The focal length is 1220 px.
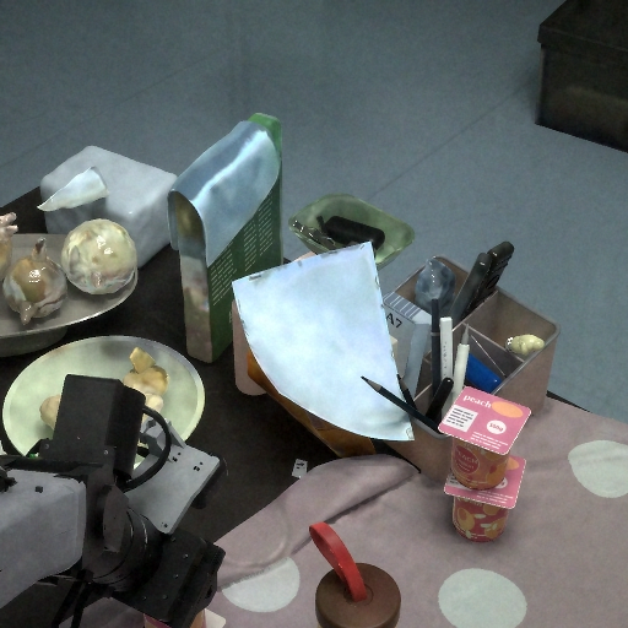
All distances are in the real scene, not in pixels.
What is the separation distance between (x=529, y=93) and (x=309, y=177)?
56.9 cm

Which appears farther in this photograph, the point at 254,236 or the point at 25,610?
the point at 254,236

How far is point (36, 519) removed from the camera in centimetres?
65.4

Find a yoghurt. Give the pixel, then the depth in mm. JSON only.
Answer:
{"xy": [476, 445], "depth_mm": 1011}

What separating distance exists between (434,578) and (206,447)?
0.26 metres

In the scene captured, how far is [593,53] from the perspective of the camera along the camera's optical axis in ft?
7.58

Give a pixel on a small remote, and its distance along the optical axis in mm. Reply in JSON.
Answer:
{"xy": [481, 268], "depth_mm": 1138}

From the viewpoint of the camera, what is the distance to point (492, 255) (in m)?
1.15

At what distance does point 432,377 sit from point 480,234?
1.08 m

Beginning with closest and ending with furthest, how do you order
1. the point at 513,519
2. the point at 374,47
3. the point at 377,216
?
the point at 513,519
the point at 377,216
the point at 374,47

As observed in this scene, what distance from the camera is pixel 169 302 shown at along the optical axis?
1.35 m

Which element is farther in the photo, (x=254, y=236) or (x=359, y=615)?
(x=254, y=236)

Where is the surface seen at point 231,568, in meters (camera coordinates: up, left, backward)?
(-0.223, 0.073, -1.066)

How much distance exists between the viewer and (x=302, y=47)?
8.981 ft

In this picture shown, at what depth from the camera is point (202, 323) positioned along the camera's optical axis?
1237 millimetres

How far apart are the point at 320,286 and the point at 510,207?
1156 millimetres

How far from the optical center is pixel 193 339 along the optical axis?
4.133ft

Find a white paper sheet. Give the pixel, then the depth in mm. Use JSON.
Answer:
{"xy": [296, 331], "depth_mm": 1150}

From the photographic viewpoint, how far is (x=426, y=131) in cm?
246.3

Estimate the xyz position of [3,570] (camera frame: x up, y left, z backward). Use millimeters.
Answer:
(-128, 155, -606)
